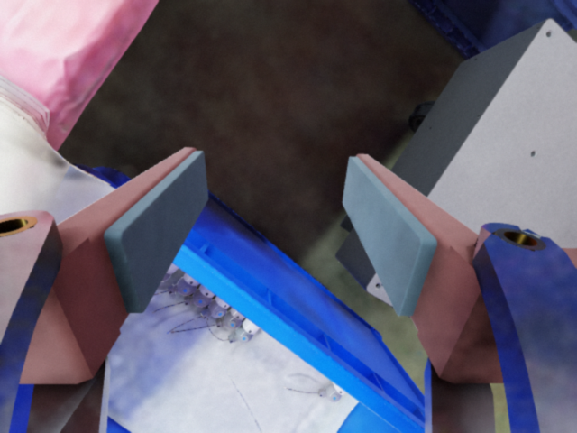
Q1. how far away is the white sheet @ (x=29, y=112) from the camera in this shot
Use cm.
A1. Depth: 14.4 cm.

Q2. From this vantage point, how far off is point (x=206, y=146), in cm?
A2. About 80.3 cm from the camera.

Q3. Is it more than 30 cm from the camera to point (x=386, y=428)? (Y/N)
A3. Y

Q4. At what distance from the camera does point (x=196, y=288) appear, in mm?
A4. Around 517 mm.

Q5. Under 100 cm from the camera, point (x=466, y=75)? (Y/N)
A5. Y

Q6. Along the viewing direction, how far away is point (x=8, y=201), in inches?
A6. It's about 5.9 in away.

